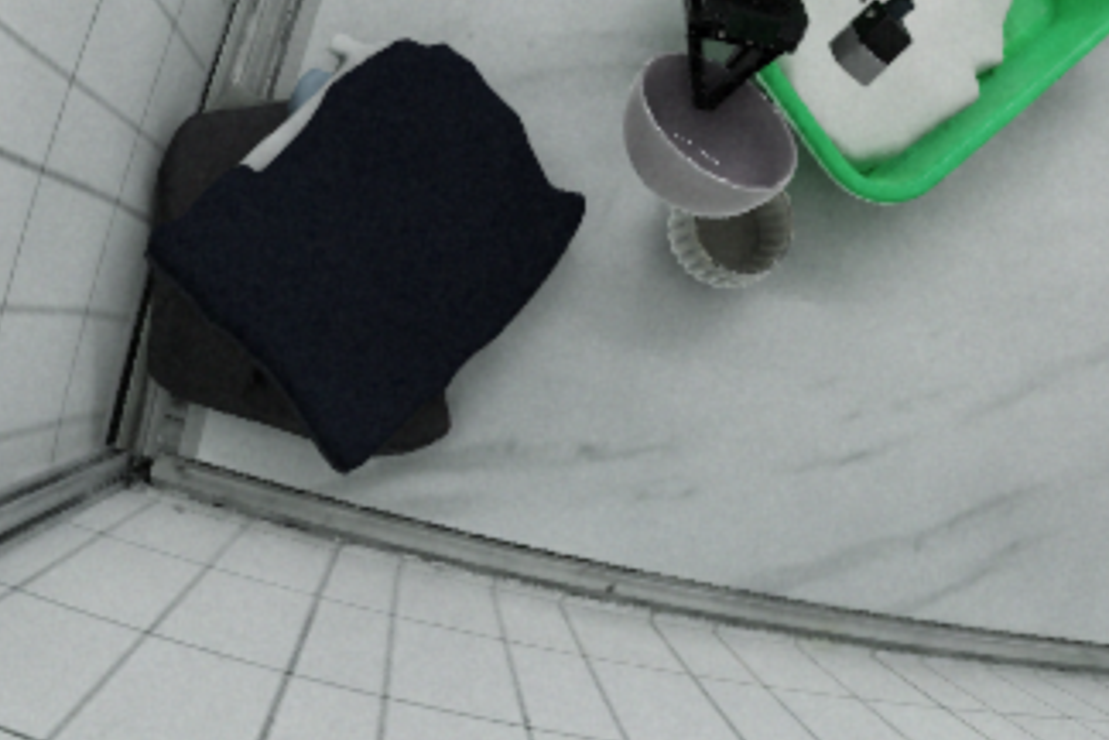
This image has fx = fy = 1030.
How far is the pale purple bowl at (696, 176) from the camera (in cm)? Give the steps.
True size ≈ 11.2 cm
Edge pixels: (626, 106), (790, 178)
Apparent size = √((790 − 626)² + (178 − 106)²) = 179 px
Depth = focal length × true size / apparent size = 1030 × 11.2 / 179 = 64.4 cm
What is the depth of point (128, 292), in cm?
79.7
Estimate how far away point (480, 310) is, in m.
0.74
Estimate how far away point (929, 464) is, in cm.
85.8
